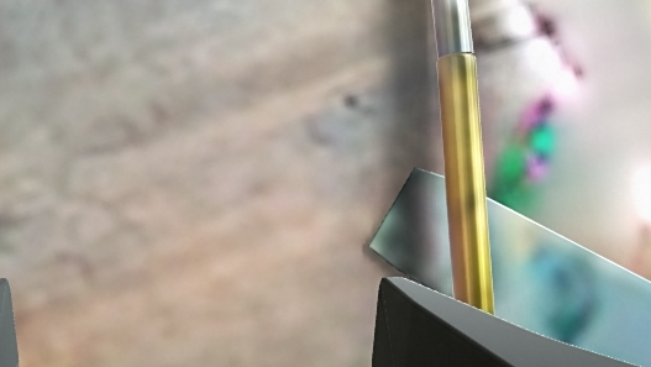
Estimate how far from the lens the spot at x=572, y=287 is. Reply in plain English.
The spot at x=572, y=287 has a depth from the camera of 18.7cm.
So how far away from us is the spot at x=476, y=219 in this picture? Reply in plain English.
The depth at the spot at x=476, y=219 is 17.2cm.
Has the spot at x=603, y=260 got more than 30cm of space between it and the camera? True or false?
false
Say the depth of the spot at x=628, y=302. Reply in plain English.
Measured from the camera, the spot at x=628, y=302 is 18.9cm away.
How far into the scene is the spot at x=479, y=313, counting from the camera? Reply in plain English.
The spot at x=479, y=313 appears at a camera distance of 8.4cm.
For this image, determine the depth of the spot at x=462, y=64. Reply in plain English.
In camera coordinates, the spot at x=462, y=64 has a depth of 17.5cm.
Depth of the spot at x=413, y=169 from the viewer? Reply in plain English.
The depth at the spot at x=413, y=169 is 18.2cm.
